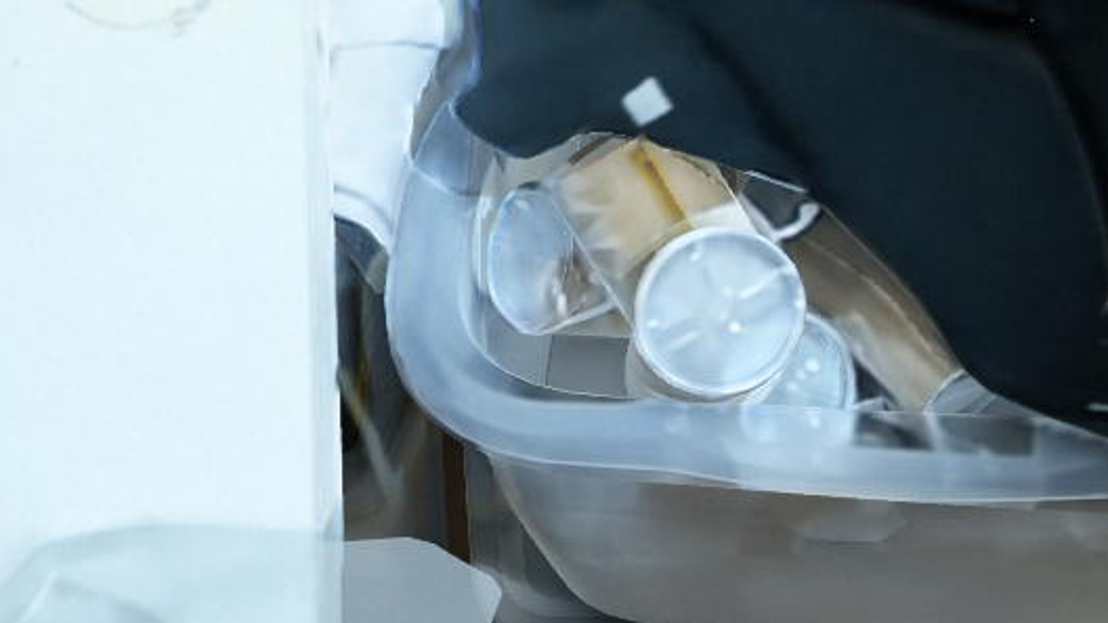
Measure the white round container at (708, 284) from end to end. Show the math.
Real size ~ 6.5 cm
Endpoints: (703, 406), (733, 226)
Apparent size = sqrt((733 - 703)**2 + (406 - 226)**2) = 182 px
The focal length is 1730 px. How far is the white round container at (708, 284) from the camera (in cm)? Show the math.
Distance = focal length * real size / apparent size = 1730 * 6.5 / 182 = 61.8 cm
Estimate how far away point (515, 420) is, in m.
0.65
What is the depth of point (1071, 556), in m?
0.74
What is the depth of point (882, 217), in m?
0.61
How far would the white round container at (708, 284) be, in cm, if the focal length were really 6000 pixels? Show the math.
Distance = focal length * real size / apparent size = 6000 * 6.5 / 182 = 214.3 cm
